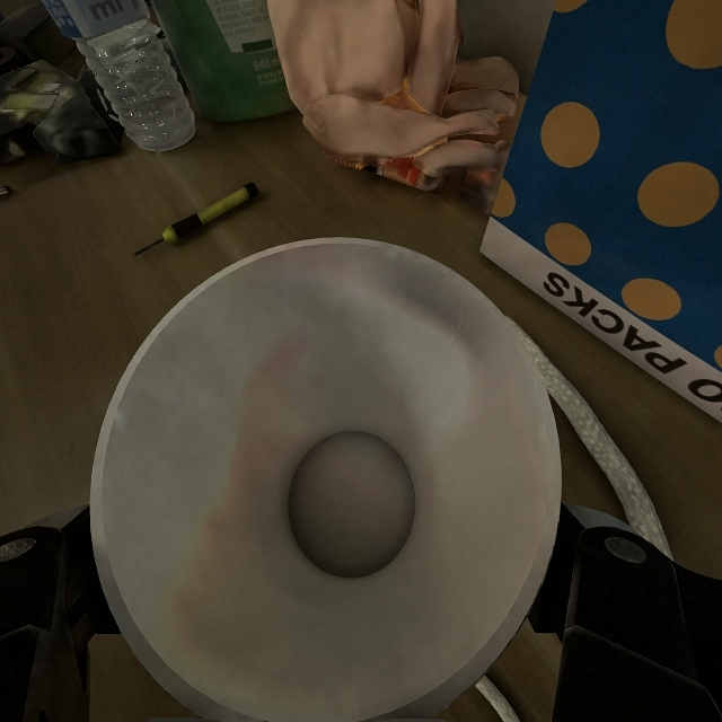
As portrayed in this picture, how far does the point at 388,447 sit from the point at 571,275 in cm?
14.9

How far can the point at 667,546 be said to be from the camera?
0.17 meters

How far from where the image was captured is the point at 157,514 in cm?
7.2

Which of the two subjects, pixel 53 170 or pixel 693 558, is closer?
pixel 693 558

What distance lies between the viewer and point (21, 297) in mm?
266

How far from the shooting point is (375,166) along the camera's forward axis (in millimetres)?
298

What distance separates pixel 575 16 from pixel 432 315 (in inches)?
5.19

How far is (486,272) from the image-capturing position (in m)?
0.26

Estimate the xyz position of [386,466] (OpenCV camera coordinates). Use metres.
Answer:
(0.012, 0.049, 0.166)

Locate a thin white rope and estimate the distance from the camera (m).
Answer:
(485, 685), 0.154 m

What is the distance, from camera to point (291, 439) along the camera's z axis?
15.1 cm

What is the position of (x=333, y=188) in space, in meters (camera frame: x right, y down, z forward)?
(-0.024, -0.147, 0.306)

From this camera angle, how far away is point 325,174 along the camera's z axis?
314mm

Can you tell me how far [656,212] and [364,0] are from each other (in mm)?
232

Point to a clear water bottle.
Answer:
(125,25)

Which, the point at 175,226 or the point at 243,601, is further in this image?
the point at 175,226

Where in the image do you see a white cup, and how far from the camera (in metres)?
(395, 517), 0.156 metres

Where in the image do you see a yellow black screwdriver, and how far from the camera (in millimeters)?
(173, 235), 276 millimeters

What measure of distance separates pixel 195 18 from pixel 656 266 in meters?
0.37

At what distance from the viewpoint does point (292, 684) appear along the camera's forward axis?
0.183 ft
